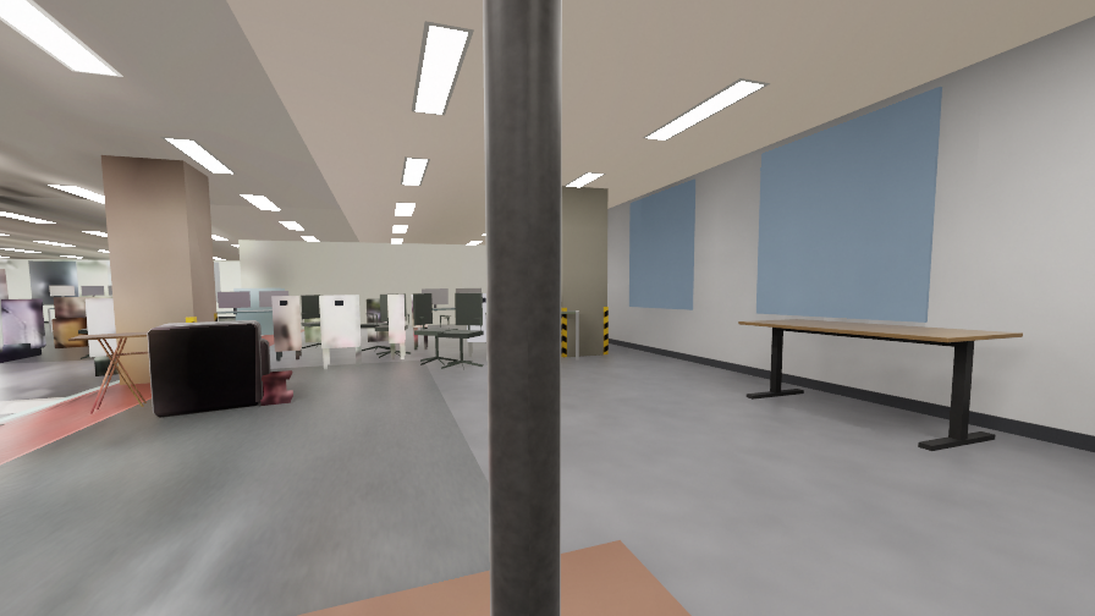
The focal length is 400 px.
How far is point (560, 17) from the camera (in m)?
0.088
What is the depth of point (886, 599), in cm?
132.9
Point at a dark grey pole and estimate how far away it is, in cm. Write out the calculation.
Pixel: (520, 539)
Edge pixels: (486, 321), (560, 321)
Span in pixels = 560 - 486 = 74 px
Actual span ≈ 1.7 cm
Depth = focal length · actual span / span in pixels = 400 · 1.7 / 74 = 9.2 cm
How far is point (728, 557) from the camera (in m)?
1.545
